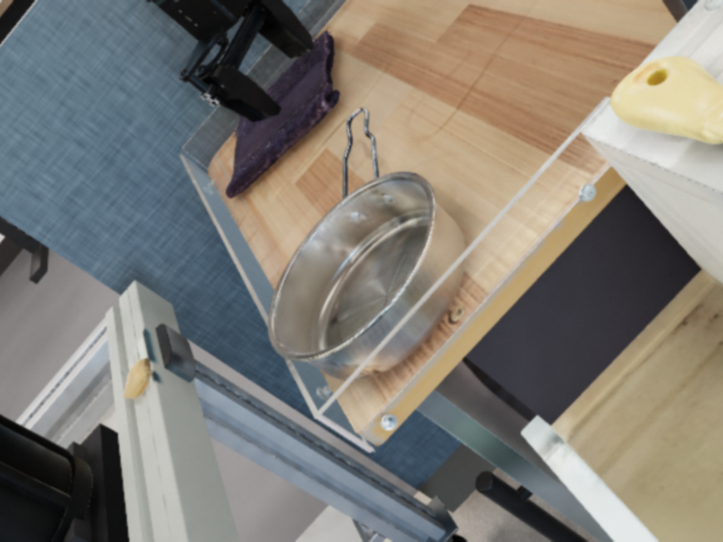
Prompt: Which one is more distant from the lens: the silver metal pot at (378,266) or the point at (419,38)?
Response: The point at (419,38)

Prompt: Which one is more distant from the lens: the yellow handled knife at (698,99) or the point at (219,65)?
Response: The point at (219,65)

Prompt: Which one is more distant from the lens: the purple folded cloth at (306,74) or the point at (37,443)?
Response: The purple folded cloth at (306,74)

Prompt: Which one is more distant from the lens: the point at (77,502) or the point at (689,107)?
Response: The point at (77,502)

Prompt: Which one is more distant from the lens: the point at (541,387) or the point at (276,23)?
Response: The point at (276,23)

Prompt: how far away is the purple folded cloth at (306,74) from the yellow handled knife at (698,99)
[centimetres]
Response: Roughly 36.8 centimeters

